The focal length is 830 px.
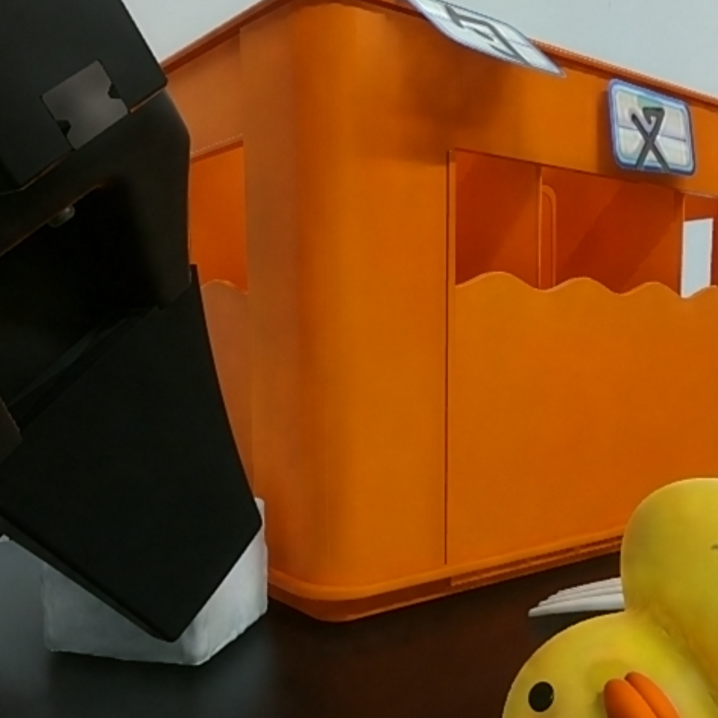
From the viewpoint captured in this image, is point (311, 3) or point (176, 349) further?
point (311, 3)

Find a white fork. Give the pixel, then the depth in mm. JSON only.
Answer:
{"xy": [609, 595], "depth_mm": 164}

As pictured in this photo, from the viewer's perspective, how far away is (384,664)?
0.152 m

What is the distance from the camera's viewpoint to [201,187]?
21.7 cm

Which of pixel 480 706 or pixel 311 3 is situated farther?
pixel 311 3

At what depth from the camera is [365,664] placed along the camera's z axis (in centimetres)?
15.2

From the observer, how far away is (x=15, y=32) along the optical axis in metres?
0.069

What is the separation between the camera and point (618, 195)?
25.6 centimetres

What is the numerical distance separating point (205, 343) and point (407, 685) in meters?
0.070

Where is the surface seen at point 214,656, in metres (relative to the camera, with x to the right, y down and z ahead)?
(-0.027, 0.057, 0.157)

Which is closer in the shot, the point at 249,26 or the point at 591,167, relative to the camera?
the point at 249,26

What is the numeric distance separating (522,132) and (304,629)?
122 millimetres

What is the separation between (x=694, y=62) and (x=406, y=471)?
39.0cm

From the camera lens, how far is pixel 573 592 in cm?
17.8

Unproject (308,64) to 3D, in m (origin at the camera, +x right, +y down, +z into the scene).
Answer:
(-0.010, -0.057, 0.166)

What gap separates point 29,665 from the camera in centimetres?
15.4

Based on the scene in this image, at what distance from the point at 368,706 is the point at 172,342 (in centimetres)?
6.8

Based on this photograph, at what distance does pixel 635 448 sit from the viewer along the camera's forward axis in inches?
8.83
